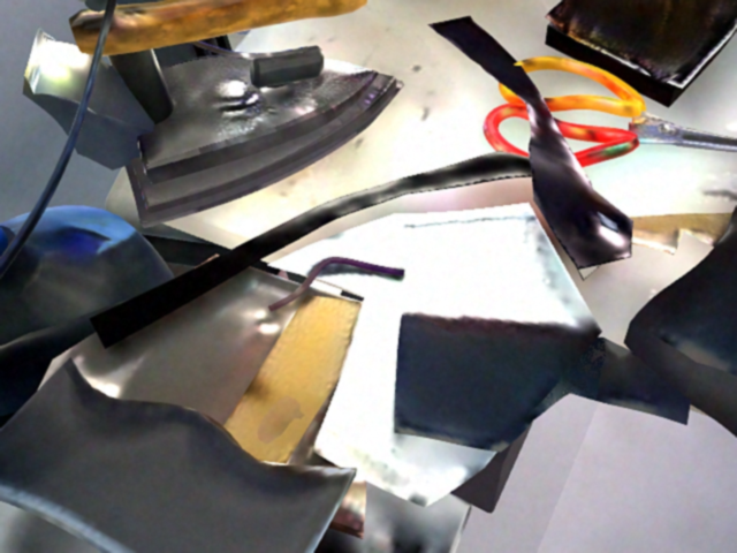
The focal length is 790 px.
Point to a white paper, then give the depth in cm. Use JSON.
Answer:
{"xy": [493, 298], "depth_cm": 49.0}

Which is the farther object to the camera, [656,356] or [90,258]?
[90,258]

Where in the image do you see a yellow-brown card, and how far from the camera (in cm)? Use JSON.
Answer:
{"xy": [316, 371], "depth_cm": 47.6}

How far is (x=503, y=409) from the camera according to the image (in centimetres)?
44.5

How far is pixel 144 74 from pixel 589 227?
303 millimetres

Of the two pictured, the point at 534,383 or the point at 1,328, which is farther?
the point at 1,328

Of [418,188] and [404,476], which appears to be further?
[418,188]

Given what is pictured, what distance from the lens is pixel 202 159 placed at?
0.527 m

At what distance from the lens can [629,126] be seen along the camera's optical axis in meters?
0.547

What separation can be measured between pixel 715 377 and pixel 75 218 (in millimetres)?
723

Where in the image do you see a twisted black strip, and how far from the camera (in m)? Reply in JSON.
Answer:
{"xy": [565, 203], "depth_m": 0.496}

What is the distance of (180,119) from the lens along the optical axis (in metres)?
0.544

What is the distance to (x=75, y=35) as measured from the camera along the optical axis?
47.7cm

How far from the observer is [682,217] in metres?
0.507

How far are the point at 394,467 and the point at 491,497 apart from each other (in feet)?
2.494

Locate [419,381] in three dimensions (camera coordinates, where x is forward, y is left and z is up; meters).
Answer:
(0.452, -0.029, -0.060)

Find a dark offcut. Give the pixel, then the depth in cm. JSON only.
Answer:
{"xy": [460, 393], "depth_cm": 44.9}

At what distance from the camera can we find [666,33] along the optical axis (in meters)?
0.563

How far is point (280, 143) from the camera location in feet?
1.794

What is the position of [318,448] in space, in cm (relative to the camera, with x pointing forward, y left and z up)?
(42.9, 2.7, -9.4)

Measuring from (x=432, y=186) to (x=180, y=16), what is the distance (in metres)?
0.193
